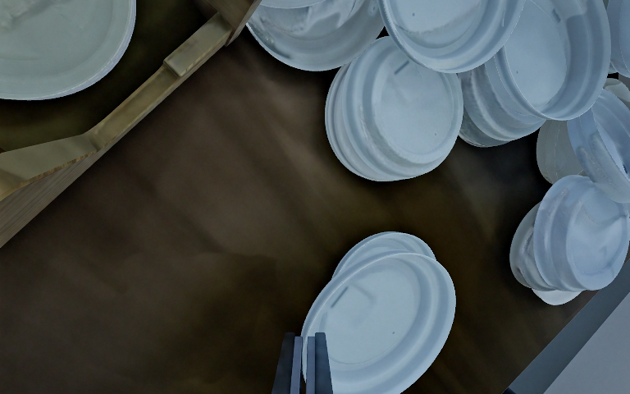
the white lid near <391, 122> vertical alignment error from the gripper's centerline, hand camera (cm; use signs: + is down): -9
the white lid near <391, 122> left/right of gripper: right
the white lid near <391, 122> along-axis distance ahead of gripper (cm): 6
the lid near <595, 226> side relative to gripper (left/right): right
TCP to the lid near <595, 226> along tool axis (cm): 11
